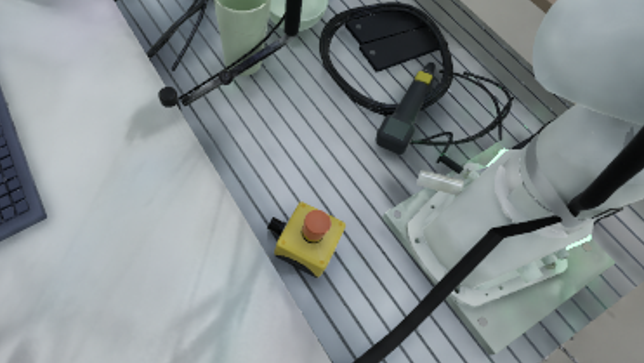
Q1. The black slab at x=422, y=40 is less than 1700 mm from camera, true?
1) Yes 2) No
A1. 1

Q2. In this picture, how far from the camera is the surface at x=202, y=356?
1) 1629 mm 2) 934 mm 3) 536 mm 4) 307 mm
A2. 3

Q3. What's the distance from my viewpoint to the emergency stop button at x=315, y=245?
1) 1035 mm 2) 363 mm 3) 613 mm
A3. 3

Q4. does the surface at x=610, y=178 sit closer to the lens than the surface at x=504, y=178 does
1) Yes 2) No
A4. 1

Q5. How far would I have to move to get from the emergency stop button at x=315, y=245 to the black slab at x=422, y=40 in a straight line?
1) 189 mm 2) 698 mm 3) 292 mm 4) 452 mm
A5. 4

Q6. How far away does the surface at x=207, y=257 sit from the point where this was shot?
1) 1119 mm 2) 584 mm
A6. 2

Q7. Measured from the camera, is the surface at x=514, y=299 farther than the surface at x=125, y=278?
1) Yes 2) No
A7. 1

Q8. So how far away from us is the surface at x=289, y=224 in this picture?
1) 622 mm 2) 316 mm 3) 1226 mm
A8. 1

